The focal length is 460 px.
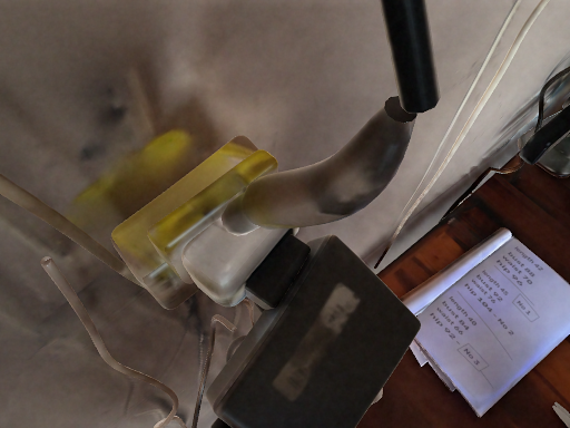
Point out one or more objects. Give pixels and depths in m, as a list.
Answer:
- white open notebook (478, 314): 0.570 m
- dark power cord (483, 174): 0.706 m

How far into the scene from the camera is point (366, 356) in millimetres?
157

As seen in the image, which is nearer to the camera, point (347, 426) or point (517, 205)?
point (347, 426)

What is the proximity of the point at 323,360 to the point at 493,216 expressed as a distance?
1.957 ft

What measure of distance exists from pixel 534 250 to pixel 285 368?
24.07 inches

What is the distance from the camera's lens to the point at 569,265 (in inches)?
24.94

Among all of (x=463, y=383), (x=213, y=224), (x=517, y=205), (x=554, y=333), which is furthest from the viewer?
(x=517, y=205)

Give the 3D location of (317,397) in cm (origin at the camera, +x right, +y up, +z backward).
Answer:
(1.1, -5.9, -14.8)

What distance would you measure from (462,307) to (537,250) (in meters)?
0.163

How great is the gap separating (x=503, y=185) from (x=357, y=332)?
62.3 centimetres

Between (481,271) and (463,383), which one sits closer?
(463,383)

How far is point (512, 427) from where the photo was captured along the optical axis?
0.540 m

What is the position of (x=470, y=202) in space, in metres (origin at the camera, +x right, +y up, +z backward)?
(0.275, 0.017, -0.679)

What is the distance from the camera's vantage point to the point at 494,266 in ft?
1.988

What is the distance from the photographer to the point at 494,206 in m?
0.675

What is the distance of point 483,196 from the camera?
2.241 ft

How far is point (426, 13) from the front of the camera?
0.062 metres

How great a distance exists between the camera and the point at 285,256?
0.163 meters
